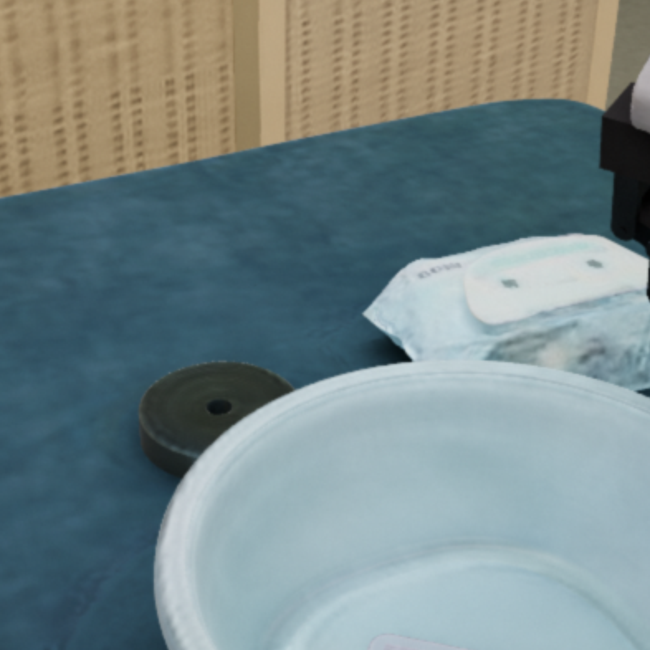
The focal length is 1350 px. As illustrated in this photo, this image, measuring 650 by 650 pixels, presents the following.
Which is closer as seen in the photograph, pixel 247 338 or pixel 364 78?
pixel 247 338

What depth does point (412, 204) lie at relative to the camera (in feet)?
3.133

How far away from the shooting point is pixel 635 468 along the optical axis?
2.008 feet

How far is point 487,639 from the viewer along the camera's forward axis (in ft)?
1.956

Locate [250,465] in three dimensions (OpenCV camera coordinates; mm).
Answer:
(-32, 61, 586)

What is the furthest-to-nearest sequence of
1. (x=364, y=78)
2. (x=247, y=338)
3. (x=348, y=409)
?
(x=364, y=78), (x=247, y=338), (x=348, y=409)

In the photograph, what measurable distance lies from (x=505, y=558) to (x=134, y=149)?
2.900ft

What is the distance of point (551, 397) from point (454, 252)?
11.24 inches

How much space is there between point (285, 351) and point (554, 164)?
1.057ft

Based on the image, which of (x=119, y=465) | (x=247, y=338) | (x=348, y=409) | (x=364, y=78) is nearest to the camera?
(x=348, y=409)

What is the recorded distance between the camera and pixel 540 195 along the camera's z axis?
3.175 feet

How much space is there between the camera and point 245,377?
738 mm

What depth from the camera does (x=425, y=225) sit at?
928 millimetres

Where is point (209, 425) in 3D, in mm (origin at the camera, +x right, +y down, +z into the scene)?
(-60, 53, 701)

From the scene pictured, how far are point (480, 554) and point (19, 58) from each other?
0.836 meters

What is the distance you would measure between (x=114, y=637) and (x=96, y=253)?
35.0cm

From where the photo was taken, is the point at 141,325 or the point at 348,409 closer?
the point at 348,409

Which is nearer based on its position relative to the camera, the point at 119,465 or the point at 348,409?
the point at 348,409

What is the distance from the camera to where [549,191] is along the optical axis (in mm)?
975

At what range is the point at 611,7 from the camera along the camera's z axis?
1.678 meters

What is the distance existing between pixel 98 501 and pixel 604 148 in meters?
0.312

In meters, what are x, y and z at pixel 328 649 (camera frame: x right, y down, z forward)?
(0.001, 0.141, 0.589)

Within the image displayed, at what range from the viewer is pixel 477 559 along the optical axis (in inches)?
25.19
